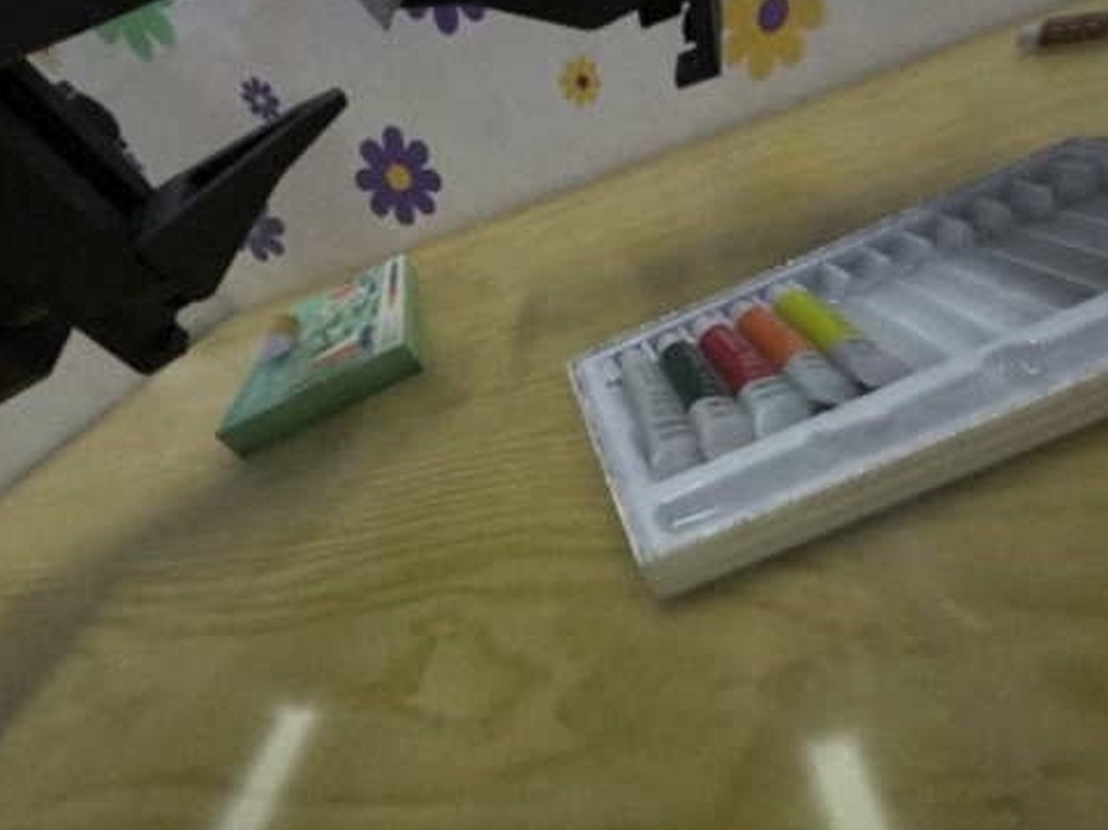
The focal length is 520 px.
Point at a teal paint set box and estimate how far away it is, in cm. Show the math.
Position in the image: (371, 315)
Endpoints: (233, 401), (418, 308)
Apparent size = sqrt((418 - 233)^2 + (401 - 308)^2) = 207 px
True size ≈ 10.7 cm
Depth = focal length * true size / apparent size = 520 * 10.7 / 207 = 26.9 cm
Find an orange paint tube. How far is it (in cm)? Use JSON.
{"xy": [808, 368], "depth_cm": 12.8}
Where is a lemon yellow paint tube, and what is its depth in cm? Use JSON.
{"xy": [863, 366], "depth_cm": 12.5}
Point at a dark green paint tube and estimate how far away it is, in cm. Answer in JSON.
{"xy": [722, 438], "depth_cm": 12.5}
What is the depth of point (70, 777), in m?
0.136
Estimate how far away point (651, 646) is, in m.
0.106
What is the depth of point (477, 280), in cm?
32.9
